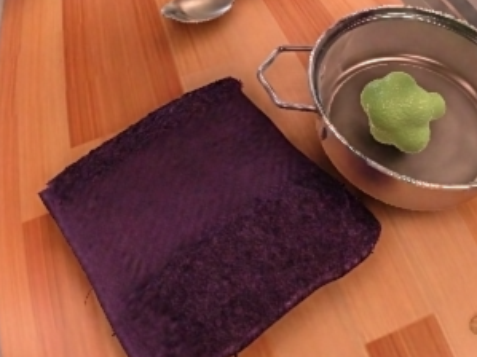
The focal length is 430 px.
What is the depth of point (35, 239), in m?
0.17
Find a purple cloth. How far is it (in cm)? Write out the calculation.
Position in the image: (222, 182)
Endpoints: (97, 299), (312, 161)
Apparent size = √((312 - 97)² + (299 - 161)²) = 255 px
Real size ≈ 9.8 cm
Distance from the camera = focal length × real size / apparent size = 430 × 9.8 / 255 = 16.5 cm
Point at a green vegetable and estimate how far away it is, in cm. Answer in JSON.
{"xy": [396, 109], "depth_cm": 15.7}
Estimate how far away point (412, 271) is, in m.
0.16
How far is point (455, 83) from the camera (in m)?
0.20
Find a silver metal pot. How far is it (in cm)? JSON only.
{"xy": [412, 37], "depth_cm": 19.3}
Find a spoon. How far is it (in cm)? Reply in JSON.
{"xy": [190, 7], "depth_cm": 22.6}
